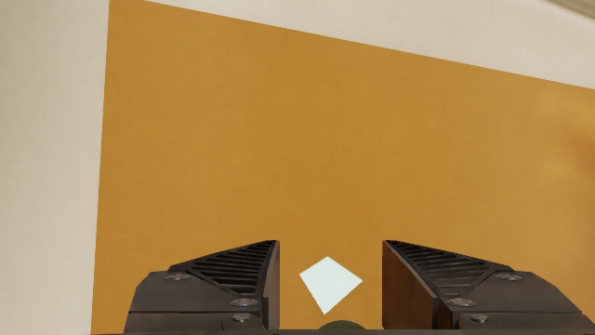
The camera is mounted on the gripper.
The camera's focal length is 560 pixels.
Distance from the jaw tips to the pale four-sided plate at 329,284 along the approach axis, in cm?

1.1 centimeters

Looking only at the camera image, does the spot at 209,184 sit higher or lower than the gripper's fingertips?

higher

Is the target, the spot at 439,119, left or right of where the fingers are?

right

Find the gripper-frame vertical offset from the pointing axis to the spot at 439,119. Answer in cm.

up: 5.2 centimeters

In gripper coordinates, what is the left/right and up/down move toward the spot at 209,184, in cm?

left: 4.0 centimeters, up: 3.0 centimeters

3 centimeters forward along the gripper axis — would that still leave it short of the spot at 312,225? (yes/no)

no

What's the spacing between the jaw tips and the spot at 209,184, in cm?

5.2 centimeters

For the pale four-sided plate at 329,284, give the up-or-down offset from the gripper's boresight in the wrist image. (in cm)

down: 0.3 centimeters

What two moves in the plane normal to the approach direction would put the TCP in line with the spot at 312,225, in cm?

left: 0.5 centimeters, up: 1.6 centimeters

